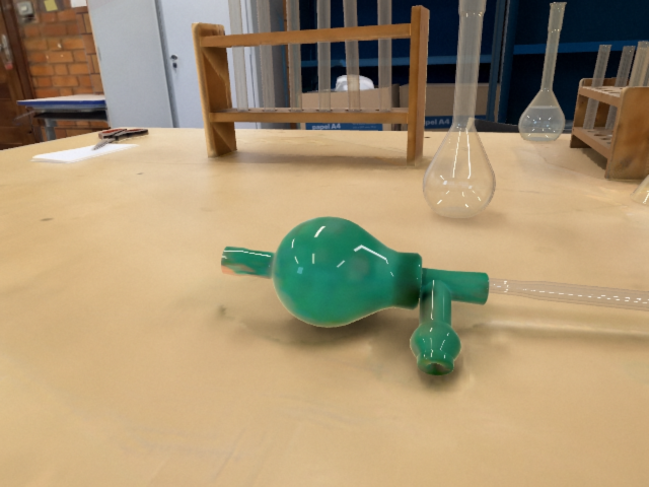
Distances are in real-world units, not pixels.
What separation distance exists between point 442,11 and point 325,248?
7.400 feet

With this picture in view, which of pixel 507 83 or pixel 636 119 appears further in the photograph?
pixel 507 83

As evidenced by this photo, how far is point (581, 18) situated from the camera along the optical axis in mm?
1953

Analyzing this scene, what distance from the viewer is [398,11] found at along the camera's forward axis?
2.164 meters

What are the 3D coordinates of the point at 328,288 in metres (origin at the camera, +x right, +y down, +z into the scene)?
(0.001, 0.019, 0.192)

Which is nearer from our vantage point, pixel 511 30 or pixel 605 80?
pixel 605 80

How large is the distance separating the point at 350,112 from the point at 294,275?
392 mm

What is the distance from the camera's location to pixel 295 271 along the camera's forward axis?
19.6 centimetres

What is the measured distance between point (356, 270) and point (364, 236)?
1.8 cm

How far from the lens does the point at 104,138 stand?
2.630ft

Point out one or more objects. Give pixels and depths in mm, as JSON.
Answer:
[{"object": "tall wooden test tube rack", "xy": [218, 107], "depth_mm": 625}, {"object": "clear volumetric flask", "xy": [552, 125], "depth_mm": 635}, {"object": "empty volumetric flask", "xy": [469, 185], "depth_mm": 337}]

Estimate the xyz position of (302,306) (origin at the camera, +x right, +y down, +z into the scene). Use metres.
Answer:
(-0.009, 0.027, 0.199)

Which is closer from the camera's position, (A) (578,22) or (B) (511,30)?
(B) (511,30)

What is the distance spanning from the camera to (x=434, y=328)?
0.182m

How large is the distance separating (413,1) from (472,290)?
7.441 ft

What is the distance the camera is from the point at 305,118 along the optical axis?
56.1 centimetres

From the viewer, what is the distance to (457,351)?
18.1 centimetres

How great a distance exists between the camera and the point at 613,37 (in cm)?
194.1
